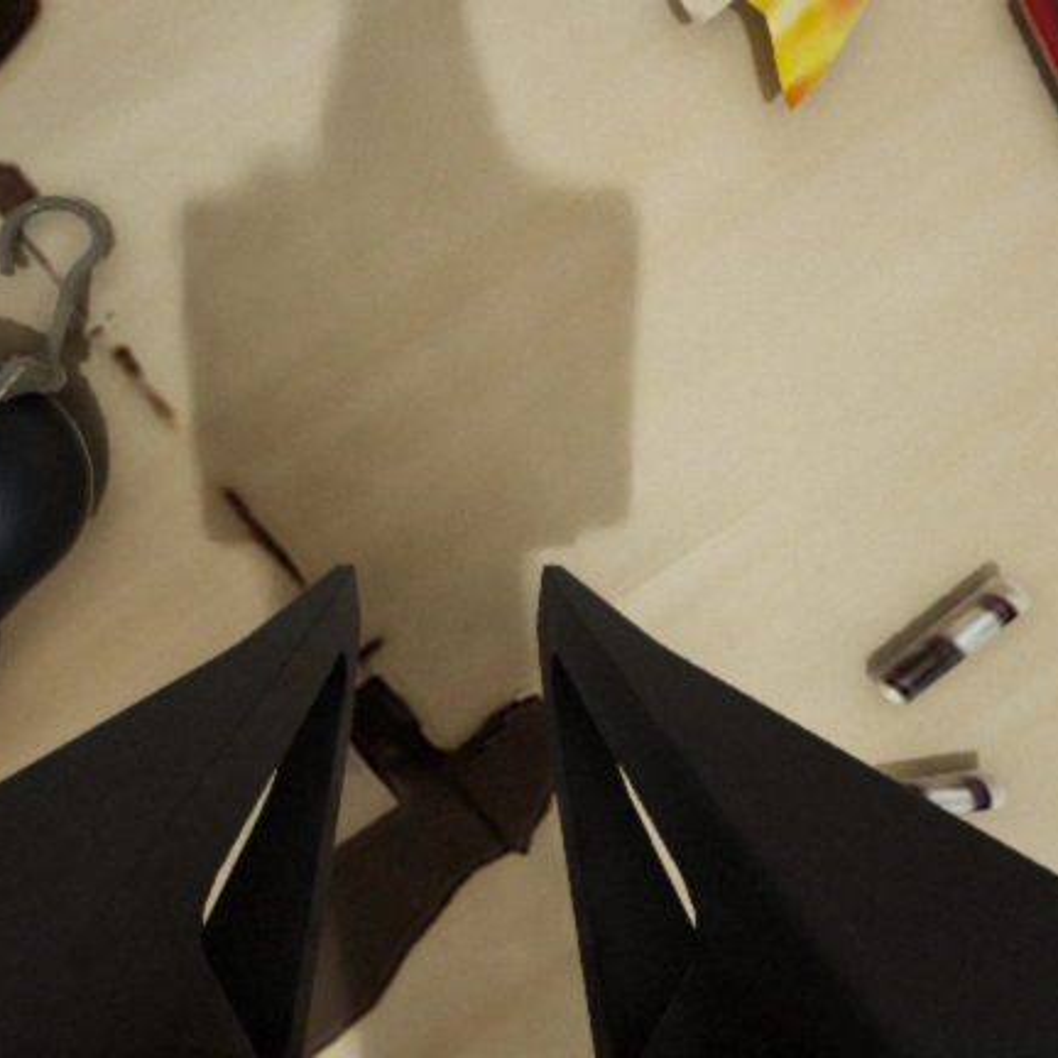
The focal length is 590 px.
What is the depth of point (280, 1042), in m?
0.066
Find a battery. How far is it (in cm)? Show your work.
Pixel: (946, 655)
Opposite edges: (884, 693), (1018, 586)
Span in pixels = √((1018 - 884)² + (693 - 586)²) = 171 px
Actual span ≈ 4.4 cm
Distance from the camera = focal length · actual span / span in pixels = 590 · 4.4 / 171 = 15.2 cm
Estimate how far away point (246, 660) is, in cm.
6.1
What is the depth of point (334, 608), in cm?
8.1
